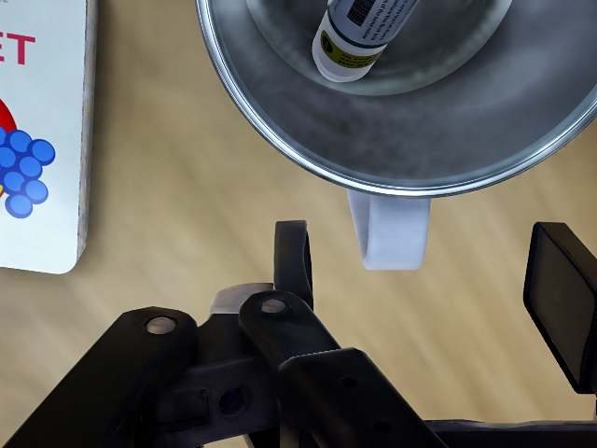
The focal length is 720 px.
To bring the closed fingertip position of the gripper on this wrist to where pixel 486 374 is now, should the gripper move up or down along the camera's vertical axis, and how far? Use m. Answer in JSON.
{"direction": "down", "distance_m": 0.054}

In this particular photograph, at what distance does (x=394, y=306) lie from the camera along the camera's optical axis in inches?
10.71

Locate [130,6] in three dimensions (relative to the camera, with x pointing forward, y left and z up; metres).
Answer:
(0.227, 0.053, 0.069)

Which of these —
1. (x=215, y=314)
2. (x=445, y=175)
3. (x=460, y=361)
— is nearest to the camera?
(x=215, y=314)

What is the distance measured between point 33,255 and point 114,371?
157mm

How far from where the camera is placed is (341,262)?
10.41 inches

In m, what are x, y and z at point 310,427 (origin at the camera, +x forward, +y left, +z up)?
(0.093, -0.002, -0.026)

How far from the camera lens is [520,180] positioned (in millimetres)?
252

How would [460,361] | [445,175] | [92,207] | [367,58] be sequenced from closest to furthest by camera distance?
[445,175] → [367,58] → [92,207] → [460,361]

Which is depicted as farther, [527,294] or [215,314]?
[527,294]

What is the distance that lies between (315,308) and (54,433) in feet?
0.609

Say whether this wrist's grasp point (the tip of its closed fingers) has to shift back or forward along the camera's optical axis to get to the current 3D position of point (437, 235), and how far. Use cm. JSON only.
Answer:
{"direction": "forward", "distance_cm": 9.0}

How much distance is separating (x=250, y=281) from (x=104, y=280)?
0.054 metres

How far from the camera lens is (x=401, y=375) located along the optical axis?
285mm

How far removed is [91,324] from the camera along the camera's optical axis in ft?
0.896

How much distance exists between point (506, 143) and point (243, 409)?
82mm

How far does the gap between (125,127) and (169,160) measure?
0.059 ft

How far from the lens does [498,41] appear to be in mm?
206

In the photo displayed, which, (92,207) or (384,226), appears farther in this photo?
(92,207)

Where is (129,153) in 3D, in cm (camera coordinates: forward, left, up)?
(24.6, 5.8, 2.4)

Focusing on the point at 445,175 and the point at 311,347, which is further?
the point at 445,175

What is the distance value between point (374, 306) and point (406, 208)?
0.371ft

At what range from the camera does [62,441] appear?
0.291 feet

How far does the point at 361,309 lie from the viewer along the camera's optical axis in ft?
0.894

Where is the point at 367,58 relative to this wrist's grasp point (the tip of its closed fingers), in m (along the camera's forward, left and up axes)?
(0.028, 0.009, 0.052)

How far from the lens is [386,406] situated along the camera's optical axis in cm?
8.9

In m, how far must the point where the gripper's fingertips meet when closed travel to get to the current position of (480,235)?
0.099
